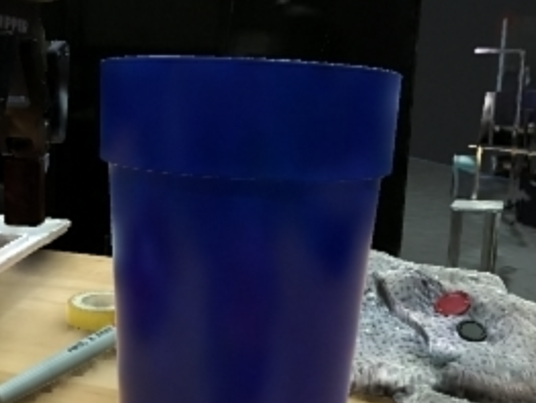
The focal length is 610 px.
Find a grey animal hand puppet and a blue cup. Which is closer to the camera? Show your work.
Grey animal hand puppet: at (463, 354), depth ≈ 30.3 cm
Blue cup: at (193, 178), depth ≈ 14.7 cm
Comparison: 14.7 < 30.3
Answer: blue cup
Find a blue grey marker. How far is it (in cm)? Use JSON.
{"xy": [33, 373], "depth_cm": 28.2}
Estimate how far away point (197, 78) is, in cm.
14.1
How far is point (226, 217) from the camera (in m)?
0.146
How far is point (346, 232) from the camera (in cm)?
15.6
